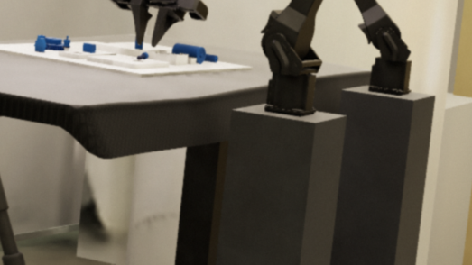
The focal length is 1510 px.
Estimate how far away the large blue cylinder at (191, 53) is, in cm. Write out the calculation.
Actual size: about 6.6 cm
Opposite edges: (172, 49), (205, 56)
Size in the image = sqrt((205 - 172)^2 + (56 - 49)^2) = 34 px
Distance = focal length * actual size / size in the image = 1510 * 6.6 / 34 = 293.1 cm
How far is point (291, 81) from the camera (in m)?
2.350
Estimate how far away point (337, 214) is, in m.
2.820
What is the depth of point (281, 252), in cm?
232.5
